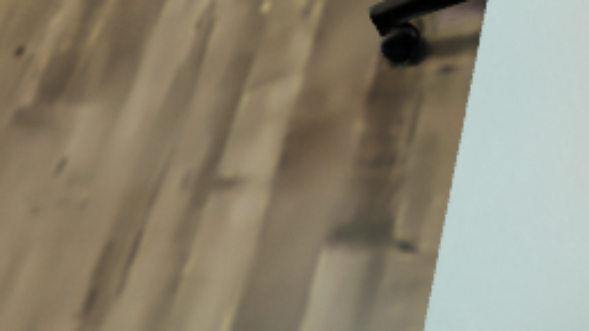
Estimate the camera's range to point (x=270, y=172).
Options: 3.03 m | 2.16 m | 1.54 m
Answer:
2.16 m
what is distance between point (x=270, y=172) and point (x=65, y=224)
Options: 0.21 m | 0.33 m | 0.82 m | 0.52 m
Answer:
0.33 m
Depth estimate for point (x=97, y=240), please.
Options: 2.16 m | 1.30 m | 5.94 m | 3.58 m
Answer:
2.16 m
